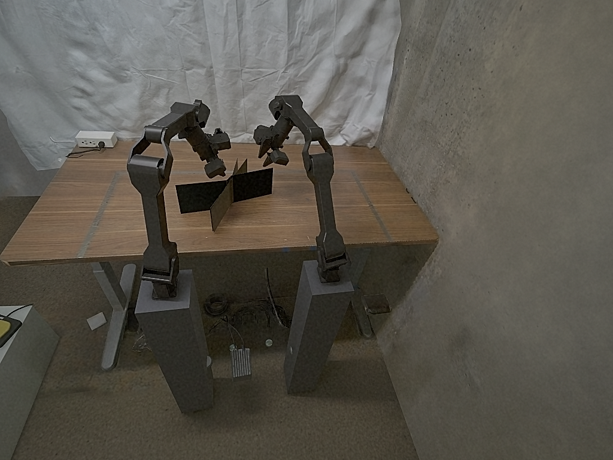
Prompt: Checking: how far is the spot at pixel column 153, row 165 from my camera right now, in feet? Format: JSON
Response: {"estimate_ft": 2.2}

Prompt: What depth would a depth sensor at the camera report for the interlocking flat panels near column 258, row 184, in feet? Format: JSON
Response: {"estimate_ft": 4.0}

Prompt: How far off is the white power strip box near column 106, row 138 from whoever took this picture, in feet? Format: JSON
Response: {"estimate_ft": 4.4}

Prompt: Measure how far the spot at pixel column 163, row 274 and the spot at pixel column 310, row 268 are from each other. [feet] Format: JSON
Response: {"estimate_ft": 1.5}

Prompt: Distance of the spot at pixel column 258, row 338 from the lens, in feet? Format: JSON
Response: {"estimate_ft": 5.7}

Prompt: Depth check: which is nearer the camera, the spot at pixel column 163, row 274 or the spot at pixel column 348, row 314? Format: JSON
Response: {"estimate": "spot at pixel column 163, row 274"}

